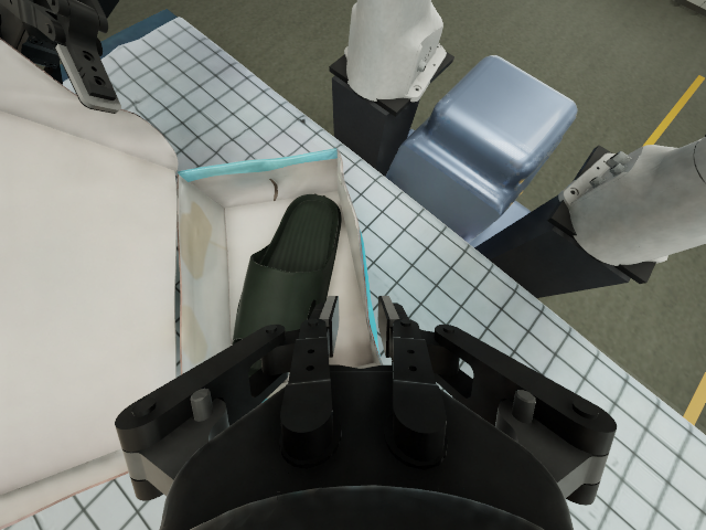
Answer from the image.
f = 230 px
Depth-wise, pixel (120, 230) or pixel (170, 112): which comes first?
pixel (120, 230)
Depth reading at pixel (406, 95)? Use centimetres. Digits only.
44.8
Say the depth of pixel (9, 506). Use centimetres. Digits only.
13.0
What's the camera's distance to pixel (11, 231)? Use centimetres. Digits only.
17.4
